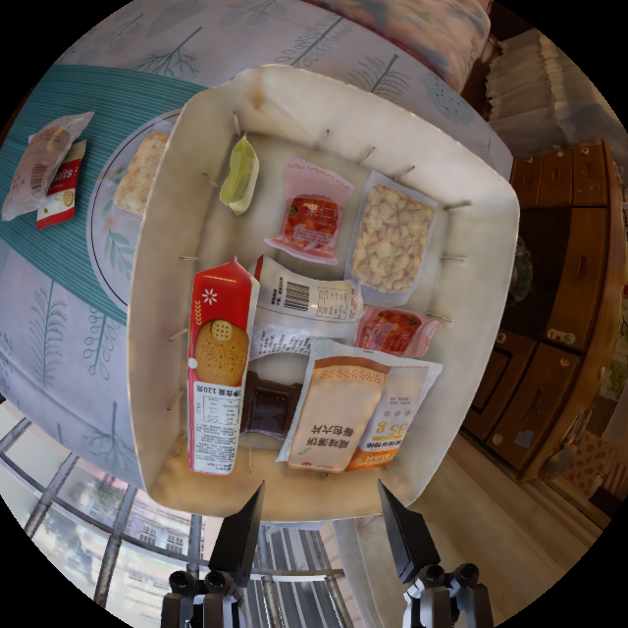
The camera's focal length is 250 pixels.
Query: Give me the side offset to the red biscuit pack at (208, 368), measured from the fingertips. (Unit: m) No need to be exact. Leave out the unit. Use signs: + is left.
Result: +0.07
Query: Check: pixel (174, 427) lies to the left of the end effector? True or false?
Result: true
Query: What planar move lines the claw up with the pink wrapped snack at (316, 225), no forward motion, in m? No need to be exact. Leave out the unit. Positive means left and down.
Result: +0.00, -0.14
Query: How far are you from the beige cracker pack at (327, 429)? Measure from the fingertips. (Unit: m) No need to be exact. Leave out the unit.
Result: 0.08
Query: Pixel (269, 283): left or right of the hand?
Result: left
Query: Ignoring left-right and up-down, how far ahead of the fingers along the approach axis is the red biscuit pack at (208, 368), in m? No need to be exact. Leave out the unit.
Result: 0.04
Query: Quick one: gripper-relative move to pixel (284, 272), all three components, in m? No need to be exact. Leave out the unit. Positive means left and down and forward.
Result: +0.03, -0.11, +0.10
